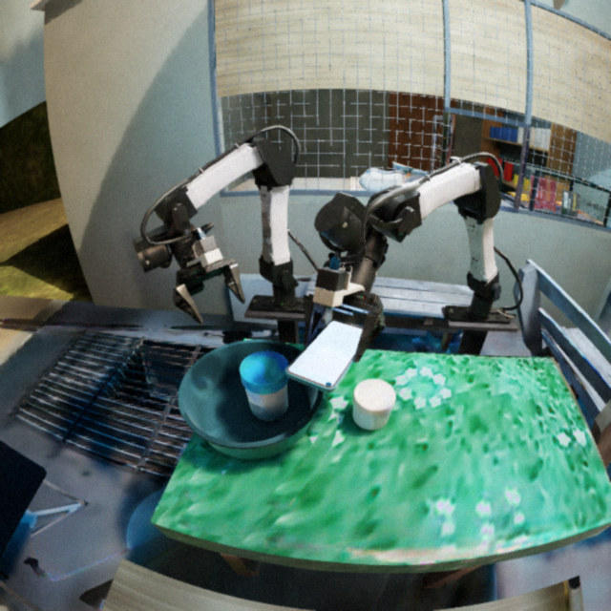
> Quick one: the blue lid located at (257, 369) or the mobile phone located at (308, 368), which is farther out from the camera?
blue lid
> Let me know the depth of the white jar located at (371, 406). (in centimeters) Digits only.
50.3
> Is the metal grate located at (79, 418) nearer than 70cm to the camera or not? Return a boolean.
False
